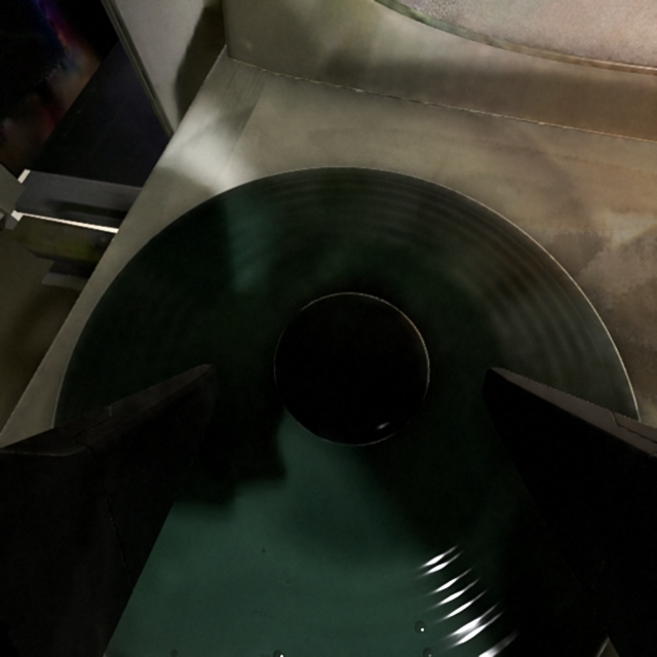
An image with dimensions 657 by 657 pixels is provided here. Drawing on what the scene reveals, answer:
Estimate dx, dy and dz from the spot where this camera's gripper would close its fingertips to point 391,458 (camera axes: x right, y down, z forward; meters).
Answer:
(0.016, 0.031, 0.017)

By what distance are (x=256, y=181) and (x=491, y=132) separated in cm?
14.7

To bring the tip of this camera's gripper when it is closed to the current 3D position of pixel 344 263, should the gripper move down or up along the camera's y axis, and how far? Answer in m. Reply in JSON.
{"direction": "up", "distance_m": 0.047}

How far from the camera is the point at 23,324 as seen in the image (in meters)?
1.126

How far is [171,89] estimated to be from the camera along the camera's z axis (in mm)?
625

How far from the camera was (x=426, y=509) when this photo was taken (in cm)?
11.9

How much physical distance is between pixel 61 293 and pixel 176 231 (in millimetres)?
1308

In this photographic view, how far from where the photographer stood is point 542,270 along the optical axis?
0.532 feet

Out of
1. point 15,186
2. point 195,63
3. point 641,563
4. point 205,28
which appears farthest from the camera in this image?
point 15,186

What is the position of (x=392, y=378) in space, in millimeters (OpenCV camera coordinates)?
(21, 17, 114)

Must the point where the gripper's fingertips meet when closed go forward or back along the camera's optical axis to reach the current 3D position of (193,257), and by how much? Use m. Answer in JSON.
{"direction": "forward", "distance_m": 0.049}

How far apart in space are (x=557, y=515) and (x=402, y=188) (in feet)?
0.511

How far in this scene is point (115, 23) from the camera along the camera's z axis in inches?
21.18

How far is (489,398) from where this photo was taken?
0.349ft

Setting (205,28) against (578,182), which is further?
(205,28)

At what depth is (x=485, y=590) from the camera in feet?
0.365

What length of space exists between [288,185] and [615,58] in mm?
192

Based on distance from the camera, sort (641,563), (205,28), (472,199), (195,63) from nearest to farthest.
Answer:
(641,563)
(472,199)
(205,28)
(195,63)

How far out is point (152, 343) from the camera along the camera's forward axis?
0.143 m

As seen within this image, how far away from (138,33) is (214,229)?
620mm

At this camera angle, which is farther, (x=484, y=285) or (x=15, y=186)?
(x=15, y=186)

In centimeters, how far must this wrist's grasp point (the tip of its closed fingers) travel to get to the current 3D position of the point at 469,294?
7.3

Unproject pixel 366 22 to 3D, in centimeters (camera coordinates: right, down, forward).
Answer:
(2.3, -18.0, 20.1)

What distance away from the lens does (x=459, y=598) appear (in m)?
0.110

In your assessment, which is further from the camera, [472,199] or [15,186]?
[15,186]

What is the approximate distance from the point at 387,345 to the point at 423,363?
0.045 feet

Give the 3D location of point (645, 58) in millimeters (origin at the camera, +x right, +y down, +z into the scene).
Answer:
(171, -146, 184)
